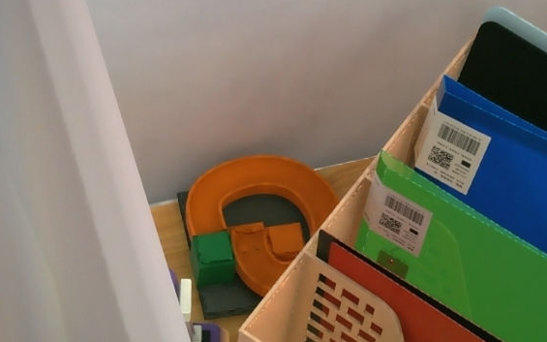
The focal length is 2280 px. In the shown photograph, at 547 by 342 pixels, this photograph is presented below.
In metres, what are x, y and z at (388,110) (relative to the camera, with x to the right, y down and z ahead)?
(0.101, -0.052, 1.994)

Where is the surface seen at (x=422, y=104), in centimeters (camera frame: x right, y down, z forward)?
(11.3, -5.1, 173.3)

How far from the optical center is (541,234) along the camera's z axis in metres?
1.737

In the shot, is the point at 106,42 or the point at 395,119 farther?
the point at 395,119

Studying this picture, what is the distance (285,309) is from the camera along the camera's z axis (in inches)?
67.56

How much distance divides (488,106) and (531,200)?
8.4cm

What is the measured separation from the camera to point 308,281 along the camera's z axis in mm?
1688

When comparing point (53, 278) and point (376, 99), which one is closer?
point (53, 278)

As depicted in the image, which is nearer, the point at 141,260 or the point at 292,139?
the point at 141,260

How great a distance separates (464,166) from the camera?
1.726 m

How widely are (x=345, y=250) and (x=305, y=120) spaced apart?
14.31 inches

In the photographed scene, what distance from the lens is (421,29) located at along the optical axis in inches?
74.41

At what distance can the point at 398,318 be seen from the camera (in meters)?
1.656

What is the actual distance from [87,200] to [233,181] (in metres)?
0.879

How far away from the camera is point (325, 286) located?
5.509ft

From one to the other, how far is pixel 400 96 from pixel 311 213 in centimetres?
13.1

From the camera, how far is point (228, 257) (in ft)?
6.275

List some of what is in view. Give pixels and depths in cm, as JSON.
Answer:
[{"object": "orange file organizer", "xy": [288, 325], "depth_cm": 175.8}]
